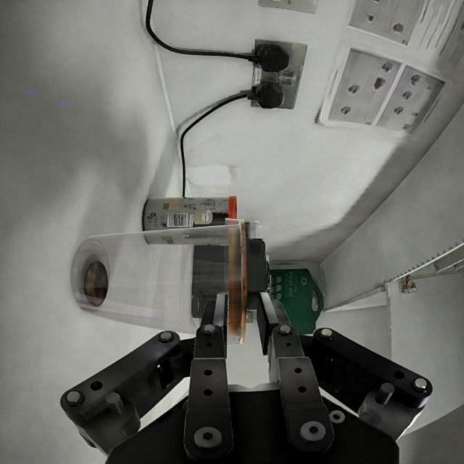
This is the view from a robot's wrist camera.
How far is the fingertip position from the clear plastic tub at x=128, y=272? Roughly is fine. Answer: approx. 0.08 meters
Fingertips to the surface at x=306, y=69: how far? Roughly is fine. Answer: approx. 0.41 meters
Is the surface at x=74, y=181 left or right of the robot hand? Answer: left
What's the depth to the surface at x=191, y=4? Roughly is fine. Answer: approx. 0.24 meters
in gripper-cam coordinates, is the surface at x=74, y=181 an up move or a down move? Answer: up
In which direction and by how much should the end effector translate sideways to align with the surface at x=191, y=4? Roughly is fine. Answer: left 0.07 meters
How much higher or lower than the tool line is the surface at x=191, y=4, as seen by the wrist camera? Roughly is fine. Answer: up 0.35 meters
